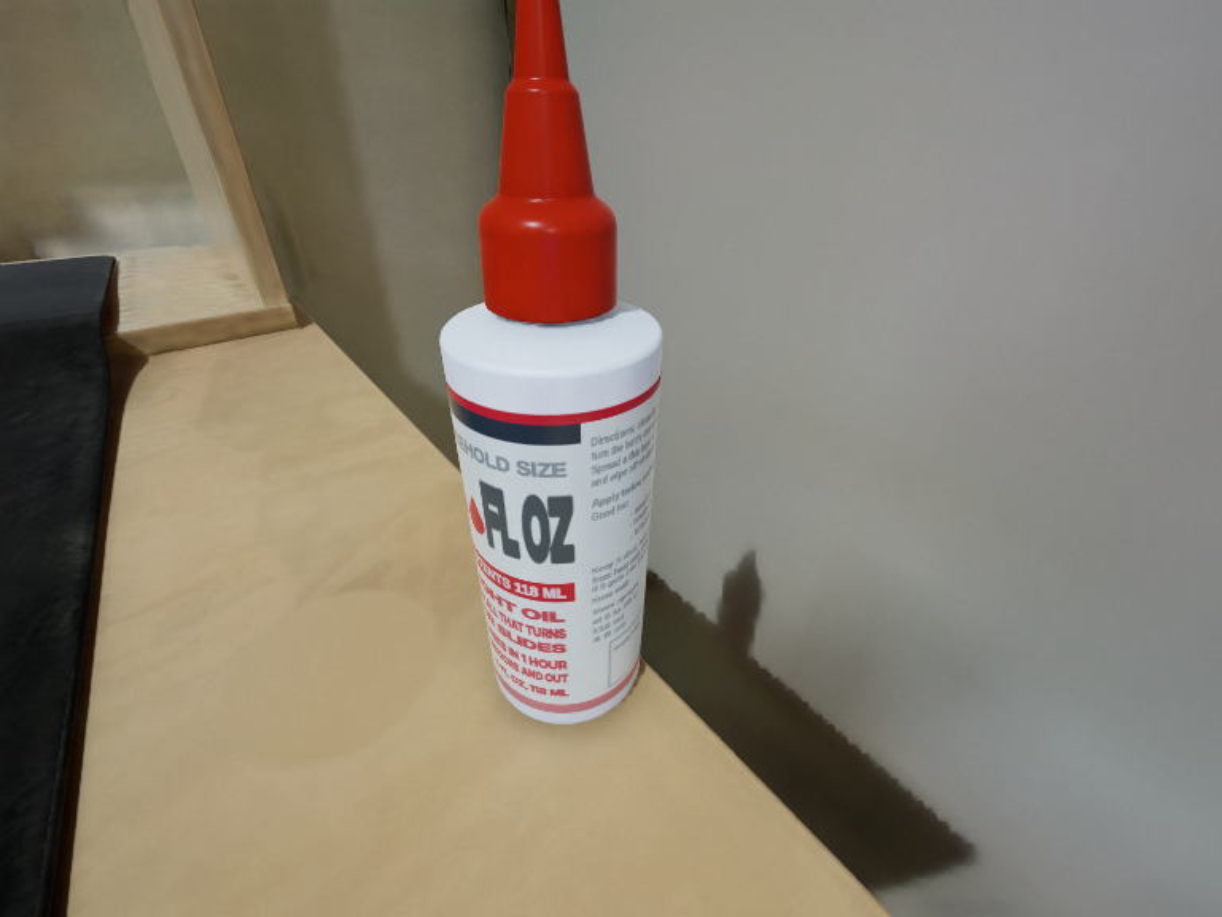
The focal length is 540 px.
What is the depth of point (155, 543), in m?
0.194
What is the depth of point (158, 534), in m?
0.198
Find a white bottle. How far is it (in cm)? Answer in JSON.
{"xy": [514, 413], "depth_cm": 8.8}
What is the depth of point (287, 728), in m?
0.138
